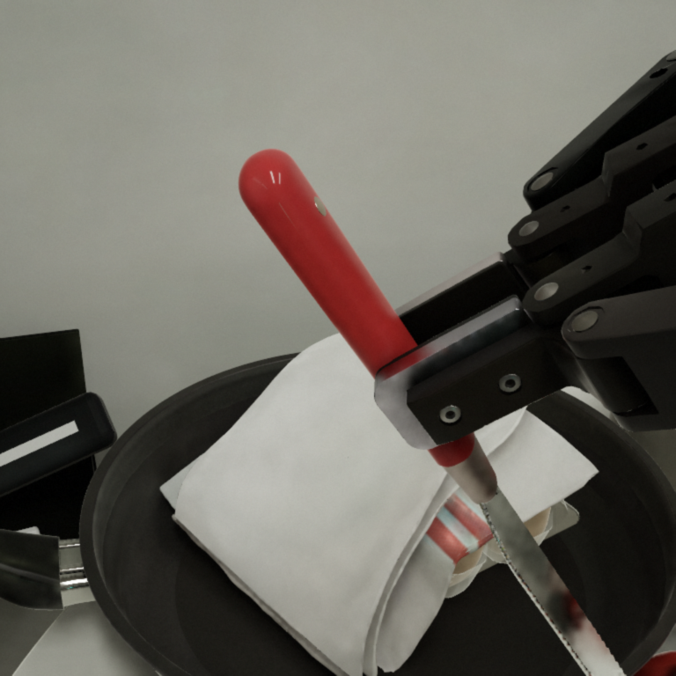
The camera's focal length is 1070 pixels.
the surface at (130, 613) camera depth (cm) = 54
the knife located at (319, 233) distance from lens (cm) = 22
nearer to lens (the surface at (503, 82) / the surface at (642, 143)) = surface at (642, 143)
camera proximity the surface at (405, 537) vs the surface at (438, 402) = surface at (438, 402)
